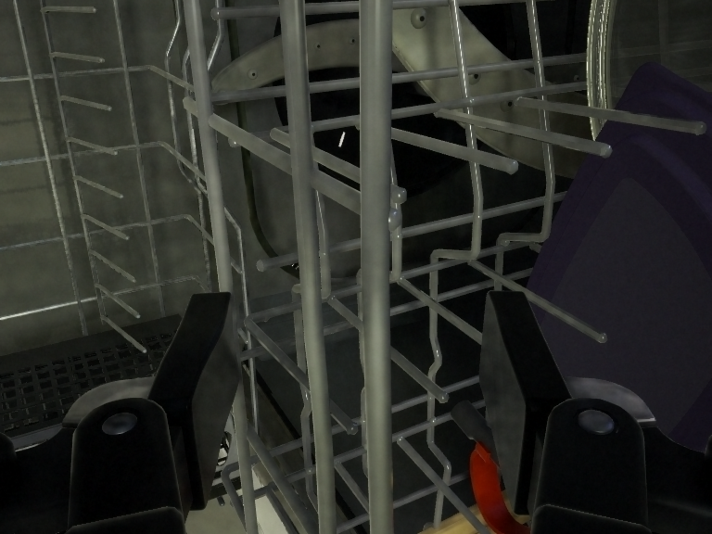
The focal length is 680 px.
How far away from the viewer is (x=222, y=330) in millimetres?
116

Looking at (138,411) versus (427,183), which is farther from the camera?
(427,183)

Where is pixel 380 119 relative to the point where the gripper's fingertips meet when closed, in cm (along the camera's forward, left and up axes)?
(-3.1, -0.4, 3.6)

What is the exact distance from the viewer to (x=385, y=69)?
0.338ft

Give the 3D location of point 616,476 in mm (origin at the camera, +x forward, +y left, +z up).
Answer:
(79, -30, -24)

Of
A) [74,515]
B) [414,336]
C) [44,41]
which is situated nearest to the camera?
[74,515]

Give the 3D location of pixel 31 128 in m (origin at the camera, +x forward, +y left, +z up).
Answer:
(0.571, 0.273, 0.117)

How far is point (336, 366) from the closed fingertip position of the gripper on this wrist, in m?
0.581

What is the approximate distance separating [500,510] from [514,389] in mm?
280

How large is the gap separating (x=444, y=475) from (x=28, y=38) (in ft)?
1.528

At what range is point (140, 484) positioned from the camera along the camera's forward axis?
0.257 feet

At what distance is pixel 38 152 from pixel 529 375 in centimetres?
57.4

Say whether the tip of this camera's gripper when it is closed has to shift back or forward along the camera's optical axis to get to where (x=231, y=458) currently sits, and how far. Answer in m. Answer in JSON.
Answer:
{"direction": "forward", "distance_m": 0.364}

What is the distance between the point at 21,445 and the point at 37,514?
0.410 meters

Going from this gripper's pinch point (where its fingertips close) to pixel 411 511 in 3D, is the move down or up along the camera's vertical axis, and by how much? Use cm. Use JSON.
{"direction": "down", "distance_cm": 17.5}

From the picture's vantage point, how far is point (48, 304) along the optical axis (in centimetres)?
63.2

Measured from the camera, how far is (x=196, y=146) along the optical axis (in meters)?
0.480

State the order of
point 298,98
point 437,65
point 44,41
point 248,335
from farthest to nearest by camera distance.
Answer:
point 44,41, point 248,335, point 437,65, point 298,98

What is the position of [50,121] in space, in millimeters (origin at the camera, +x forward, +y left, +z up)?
(575, 259, 123)

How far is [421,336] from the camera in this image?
0.766 metres

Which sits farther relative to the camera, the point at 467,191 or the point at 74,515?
the point at 467,191

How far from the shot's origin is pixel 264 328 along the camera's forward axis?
68.7cm

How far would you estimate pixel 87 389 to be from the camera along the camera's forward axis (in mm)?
498

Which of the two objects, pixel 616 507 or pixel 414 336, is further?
pixel 414 336

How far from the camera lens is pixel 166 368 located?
0.106m

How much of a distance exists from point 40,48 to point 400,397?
44.0 cm

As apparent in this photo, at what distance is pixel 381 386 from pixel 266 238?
602 millimetres
